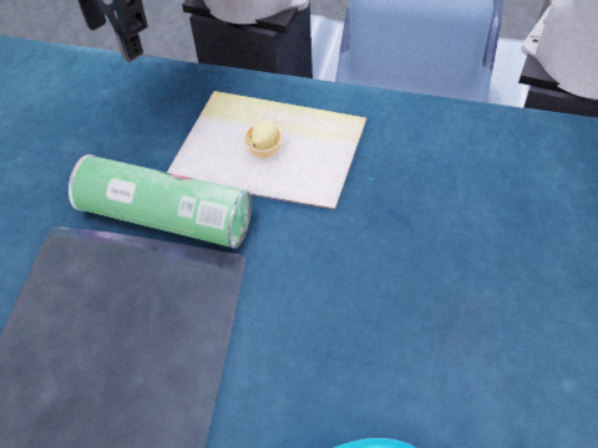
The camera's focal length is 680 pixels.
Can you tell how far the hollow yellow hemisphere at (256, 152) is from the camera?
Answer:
82.7 centimeters
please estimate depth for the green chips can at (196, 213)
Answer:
73.1 centimeters
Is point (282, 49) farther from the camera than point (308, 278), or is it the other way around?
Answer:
Point (282, 49)
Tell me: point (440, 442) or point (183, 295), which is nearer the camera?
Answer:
Point (440, 442)
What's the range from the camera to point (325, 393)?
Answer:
66.6 centimeters
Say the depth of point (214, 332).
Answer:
70.8 centimeters
